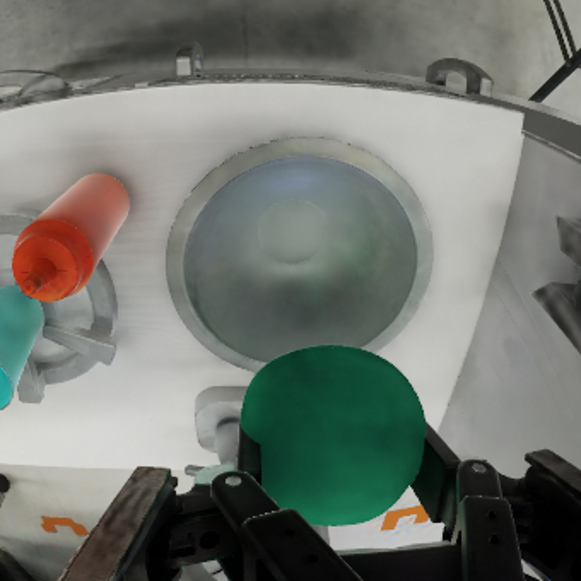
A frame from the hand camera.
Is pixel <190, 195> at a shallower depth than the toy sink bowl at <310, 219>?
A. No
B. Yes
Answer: B
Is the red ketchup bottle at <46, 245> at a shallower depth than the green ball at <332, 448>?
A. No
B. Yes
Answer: A
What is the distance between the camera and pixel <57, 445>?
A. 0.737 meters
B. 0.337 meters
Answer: B
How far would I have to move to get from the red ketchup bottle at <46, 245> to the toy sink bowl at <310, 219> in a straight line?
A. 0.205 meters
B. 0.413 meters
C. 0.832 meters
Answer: A
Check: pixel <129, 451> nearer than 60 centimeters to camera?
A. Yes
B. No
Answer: A
